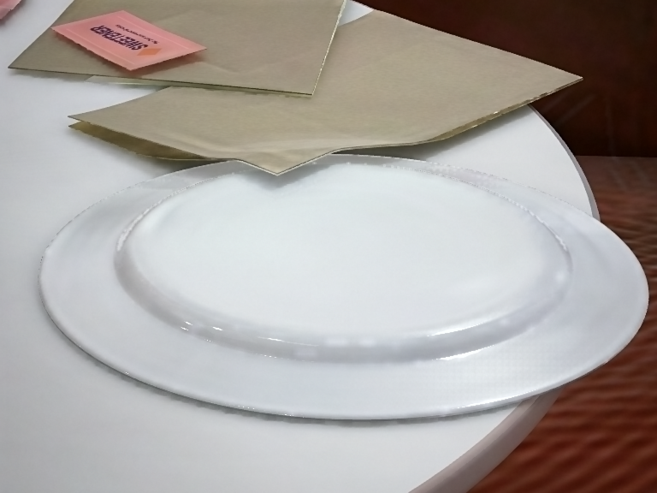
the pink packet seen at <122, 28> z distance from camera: 98.1 cm.
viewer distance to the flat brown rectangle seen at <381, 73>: 95.0 cm.
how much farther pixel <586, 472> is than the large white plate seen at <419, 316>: 47.2 cm.
